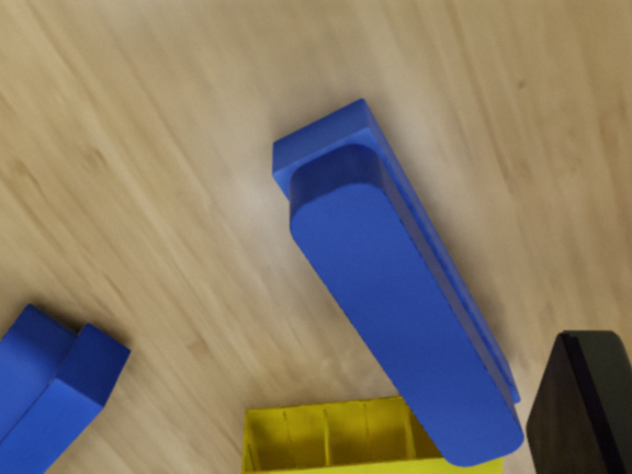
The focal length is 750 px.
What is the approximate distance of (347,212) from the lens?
0.196 meters

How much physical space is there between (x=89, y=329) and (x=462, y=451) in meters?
0.136

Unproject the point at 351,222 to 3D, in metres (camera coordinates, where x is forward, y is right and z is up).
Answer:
(0.198, 0.009, 0.004)

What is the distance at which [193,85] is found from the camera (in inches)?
8.54

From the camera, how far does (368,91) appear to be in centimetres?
22.0

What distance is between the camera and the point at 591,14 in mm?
209

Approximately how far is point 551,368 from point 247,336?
0.186m

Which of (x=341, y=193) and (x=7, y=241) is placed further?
(x=7, y=241)

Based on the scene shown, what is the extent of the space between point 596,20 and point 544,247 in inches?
3.08

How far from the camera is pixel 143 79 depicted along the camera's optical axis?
0.215 meters

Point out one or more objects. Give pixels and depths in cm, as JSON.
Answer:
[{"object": "long blue toy brick", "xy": [349, 244], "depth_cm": 20.2}]

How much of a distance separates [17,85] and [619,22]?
0.562ft

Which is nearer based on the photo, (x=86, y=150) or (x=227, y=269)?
(x=86, y=150)

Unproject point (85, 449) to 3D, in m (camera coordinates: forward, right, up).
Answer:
(0.309, -0.096, -0.088)

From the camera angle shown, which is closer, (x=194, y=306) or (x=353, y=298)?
(x=353, y=298)

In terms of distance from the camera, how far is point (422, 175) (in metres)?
0.237

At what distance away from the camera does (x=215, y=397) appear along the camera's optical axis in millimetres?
294

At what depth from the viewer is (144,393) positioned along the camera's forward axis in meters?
0.291
